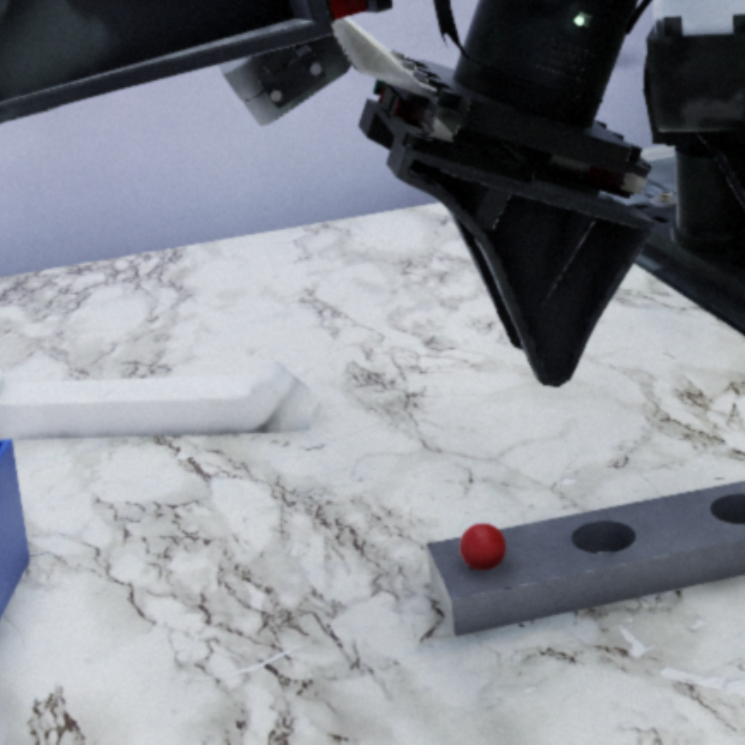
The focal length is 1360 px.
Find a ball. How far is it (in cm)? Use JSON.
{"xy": [487, 550], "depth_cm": 51.0}
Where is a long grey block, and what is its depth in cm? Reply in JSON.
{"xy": [641, 538], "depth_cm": 52.6}
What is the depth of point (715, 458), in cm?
62.0
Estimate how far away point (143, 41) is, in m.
0.297
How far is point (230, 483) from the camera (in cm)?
64.0
